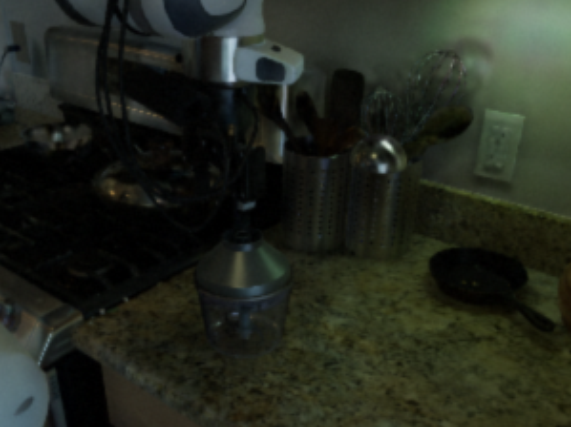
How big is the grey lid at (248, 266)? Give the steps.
True size ≈ 10.2 cm
Opposite edges: (216, 299), (270, 245)
Size in the image = √((270 − 216)² + (299 − 245)²) = 76 px
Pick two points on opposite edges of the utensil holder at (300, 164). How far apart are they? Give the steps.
True size ≈ 11.4 cm
Opposite edges: (282, 192), (347, 194)
Size in the image = √((347 − 282)² + (194 − 192)²) = 65 px
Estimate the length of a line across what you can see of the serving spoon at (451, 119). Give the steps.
True size ≈ 8.0 cm
Opposite edges: (427, 143), (465, 106)
Size in the image = √((465 − 427)² + (143 − 106)²) = 53 px
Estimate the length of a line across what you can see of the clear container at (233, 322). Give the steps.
True size ≈ 10.9 cm
Opposite edges: (204, 324), (284, 321)
Size in the image = √((284 − 204)² + (324 − 321)²) = 80 px
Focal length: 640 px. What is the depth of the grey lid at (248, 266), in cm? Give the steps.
Distance = focal length × true size ÷ size in the image = 640 × 10.2 ÷ 76 = 85.9 cm
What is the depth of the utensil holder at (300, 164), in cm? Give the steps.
Distance = focal length × true size ÷ size in the image = 640 × 11.4 ÷ 65 = 112.2 cm
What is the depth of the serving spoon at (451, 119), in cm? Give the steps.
Distance = focal length × true size ÷ size in the image = 640 × 8.0 ÷ 53 = 96.6 cm
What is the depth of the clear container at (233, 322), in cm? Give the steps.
Distance = focal length × true size ÷ size in the image = 640 × 10.9 ÷ 80 = 87.2 cm
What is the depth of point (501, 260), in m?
1.09
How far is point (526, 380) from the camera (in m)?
0.85
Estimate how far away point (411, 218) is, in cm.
111.5
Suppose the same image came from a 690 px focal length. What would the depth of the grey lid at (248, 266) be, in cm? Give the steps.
Distance = focal length × true size ÷ size in the image = 690 × 10.2 ÷ 76 = 92.6 cm
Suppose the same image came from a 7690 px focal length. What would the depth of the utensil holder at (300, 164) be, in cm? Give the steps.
Distance = focal length × true size ÷ size in the image = 7690 × 11.4 ÷ 65 = 1348.7 cm
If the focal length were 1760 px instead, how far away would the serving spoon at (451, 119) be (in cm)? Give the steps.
Distance = focal length × true size ÷ size in the image = 1760 × 8.0 ÷ 53 = 265.7 cm
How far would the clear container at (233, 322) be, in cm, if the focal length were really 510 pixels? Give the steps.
Distance = focal length × true size ÷ size in the image = 510 × 10.9 ÷ 80 = 69.5 cm
